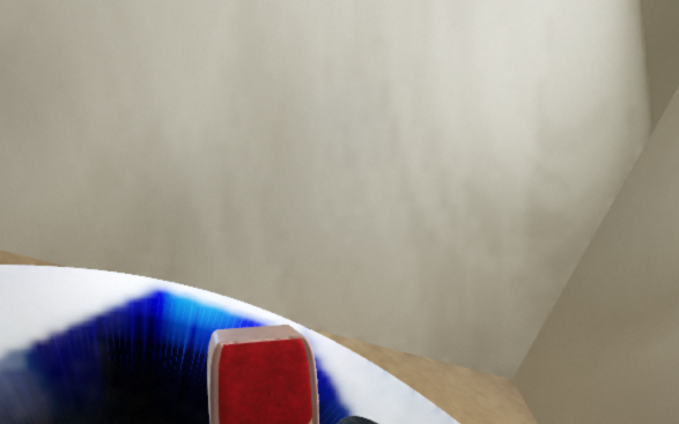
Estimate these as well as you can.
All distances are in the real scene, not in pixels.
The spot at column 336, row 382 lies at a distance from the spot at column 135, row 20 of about 169 cm.
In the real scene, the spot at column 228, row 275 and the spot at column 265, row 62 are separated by 97 cm, point to point.
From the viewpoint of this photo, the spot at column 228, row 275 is 199 cm away.
